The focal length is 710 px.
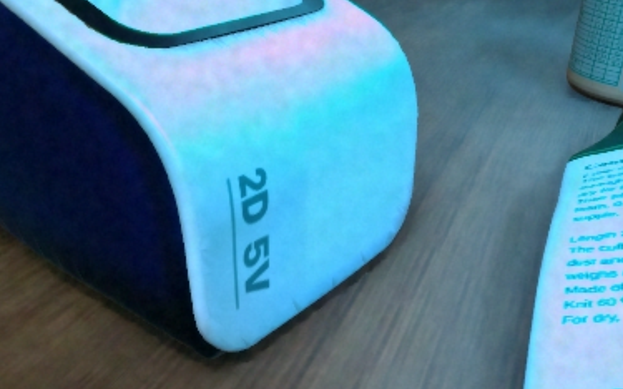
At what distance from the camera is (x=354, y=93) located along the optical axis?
168 mm

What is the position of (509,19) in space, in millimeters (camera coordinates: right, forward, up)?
(139, 517, 123)

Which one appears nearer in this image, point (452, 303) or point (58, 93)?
point (58, 93)

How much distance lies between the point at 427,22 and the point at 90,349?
0.394m

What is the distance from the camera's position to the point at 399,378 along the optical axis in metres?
0.151

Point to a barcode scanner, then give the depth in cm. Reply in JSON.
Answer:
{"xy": [191, 155], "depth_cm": 12.8}

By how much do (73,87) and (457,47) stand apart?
331 millimetres

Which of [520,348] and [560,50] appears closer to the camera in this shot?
[520,348]

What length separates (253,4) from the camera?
0.634ft

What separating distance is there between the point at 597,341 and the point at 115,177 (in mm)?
97

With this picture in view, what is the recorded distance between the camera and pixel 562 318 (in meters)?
0.144

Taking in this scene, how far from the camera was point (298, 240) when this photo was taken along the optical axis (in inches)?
6.17

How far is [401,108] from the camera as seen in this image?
0.609ft

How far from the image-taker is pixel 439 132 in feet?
0.966

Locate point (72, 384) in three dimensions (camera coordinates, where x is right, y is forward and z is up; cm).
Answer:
(-5.0, 14.2, -3.9)

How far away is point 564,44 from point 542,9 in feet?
0.385

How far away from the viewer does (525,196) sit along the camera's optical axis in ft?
0.790

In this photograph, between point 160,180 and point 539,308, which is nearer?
point 160,180
